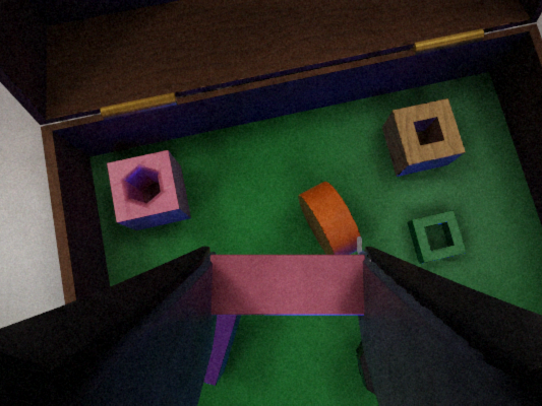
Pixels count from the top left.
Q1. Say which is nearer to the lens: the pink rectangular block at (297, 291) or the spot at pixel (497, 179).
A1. the pink rectangular block at (297, 291)

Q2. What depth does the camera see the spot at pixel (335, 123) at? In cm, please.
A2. 21.6 centimetres

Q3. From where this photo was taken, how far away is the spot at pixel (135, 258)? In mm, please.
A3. 205 millimetres

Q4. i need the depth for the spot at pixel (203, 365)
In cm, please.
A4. 8.0 centimetres

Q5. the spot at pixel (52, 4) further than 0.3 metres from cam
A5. no

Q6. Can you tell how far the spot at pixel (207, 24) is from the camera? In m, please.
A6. 0.194 metres

